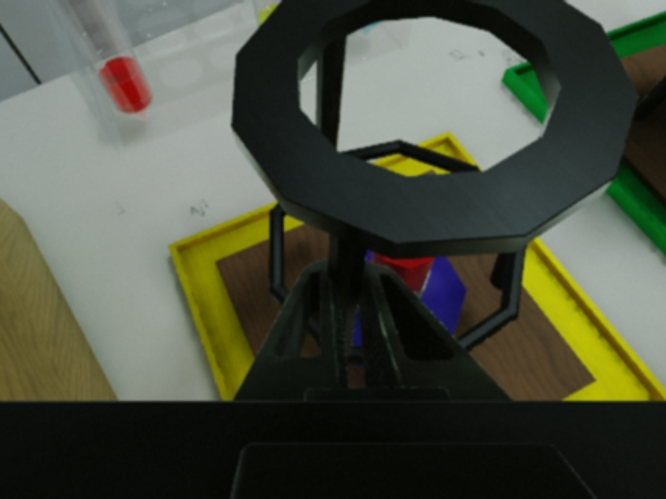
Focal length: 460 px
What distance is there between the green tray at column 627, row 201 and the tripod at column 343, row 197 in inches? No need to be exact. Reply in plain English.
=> Best guess: 10 in.
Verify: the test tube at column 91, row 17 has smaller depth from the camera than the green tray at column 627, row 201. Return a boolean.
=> True
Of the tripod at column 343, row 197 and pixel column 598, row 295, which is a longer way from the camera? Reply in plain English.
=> Looks like pixel column 598, row 295.
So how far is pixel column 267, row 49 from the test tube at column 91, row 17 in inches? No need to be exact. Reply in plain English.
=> approx 7 in
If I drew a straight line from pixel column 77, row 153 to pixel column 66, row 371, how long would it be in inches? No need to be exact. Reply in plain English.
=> Close to 7 in.
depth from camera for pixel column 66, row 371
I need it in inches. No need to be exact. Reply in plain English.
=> 8 in from the camera.
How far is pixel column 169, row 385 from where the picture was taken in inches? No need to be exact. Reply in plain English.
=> 9 in from the camera.
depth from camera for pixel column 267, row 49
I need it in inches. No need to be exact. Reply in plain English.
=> Roughly 5 in from the viewpoint.
